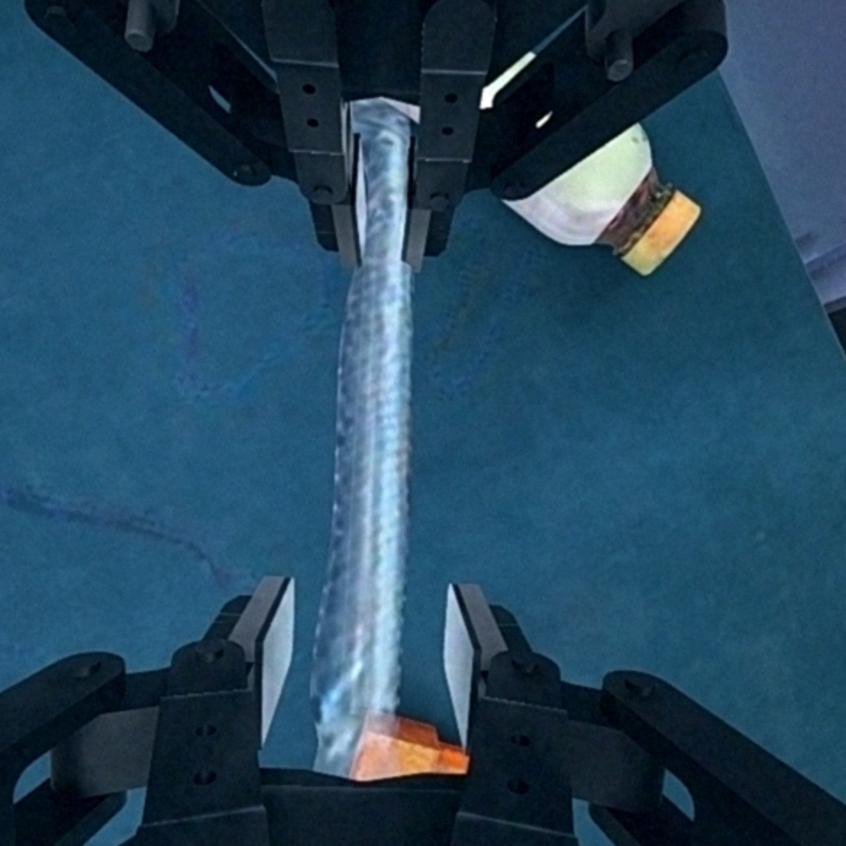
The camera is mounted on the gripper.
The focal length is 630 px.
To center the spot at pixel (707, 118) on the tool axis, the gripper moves 0.187 m right and 0.192 m up.
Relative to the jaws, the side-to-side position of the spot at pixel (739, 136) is 0.205 m right.
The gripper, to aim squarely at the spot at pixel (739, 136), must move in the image up.
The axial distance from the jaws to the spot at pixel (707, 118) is 0.242 m.
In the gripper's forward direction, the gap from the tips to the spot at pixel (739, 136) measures 0.240 m.
